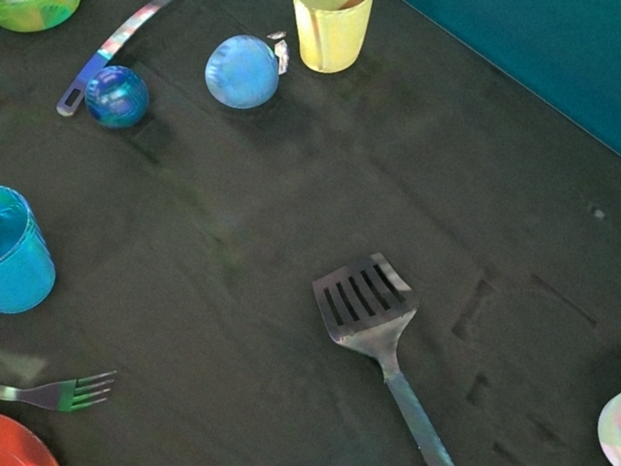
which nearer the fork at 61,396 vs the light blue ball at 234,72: The fork.
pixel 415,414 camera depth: 45.4 cm.
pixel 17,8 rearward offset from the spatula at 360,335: 21.2 cm.
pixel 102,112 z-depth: 60.3 cm.
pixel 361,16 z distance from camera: 60.9 cm.
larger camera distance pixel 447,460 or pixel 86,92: Pixel 86,92.
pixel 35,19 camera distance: 69.6 cm.
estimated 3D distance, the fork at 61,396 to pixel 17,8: 40.2 cm.
